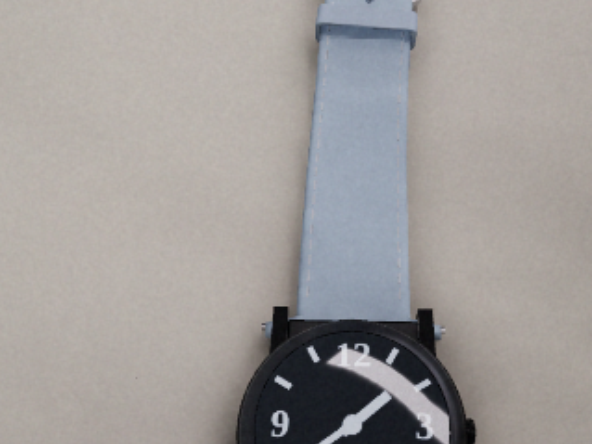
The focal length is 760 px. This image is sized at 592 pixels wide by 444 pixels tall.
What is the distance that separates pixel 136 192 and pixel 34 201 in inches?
0.78

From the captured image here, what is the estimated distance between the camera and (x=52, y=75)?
0.555 ft

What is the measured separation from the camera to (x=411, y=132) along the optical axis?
158mm

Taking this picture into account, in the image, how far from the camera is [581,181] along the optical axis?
0.495 feet

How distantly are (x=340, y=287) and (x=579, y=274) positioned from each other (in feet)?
0.150

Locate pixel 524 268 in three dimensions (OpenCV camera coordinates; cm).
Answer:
(4.3, 0.9, 14.3)

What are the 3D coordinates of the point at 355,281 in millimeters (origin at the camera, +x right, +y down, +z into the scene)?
(11, 11, 138)

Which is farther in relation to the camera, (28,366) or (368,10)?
(368,10)

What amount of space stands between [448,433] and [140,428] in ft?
0.170

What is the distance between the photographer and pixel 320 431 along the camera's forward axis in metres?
0.120

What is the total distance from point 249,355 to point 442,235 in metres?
0.043

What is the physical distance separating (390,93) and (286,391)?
0.068 m

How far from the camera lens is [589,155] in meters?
0.154

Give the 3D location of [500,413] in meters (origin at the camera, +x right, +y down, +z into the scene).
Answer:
(0.035, 0.033, 0.130)

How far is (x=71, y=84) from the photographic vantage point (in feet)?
0.550

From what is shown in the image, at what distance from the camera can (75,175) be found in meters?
0.157

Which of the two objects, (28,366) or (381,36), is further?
(381,36)

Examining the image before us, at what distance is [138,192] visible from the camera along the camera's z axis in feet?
0.506

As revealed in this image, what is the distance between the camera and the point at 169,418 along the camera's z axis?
133 mm

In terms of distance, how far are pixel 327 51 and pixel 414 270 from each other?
51 mm
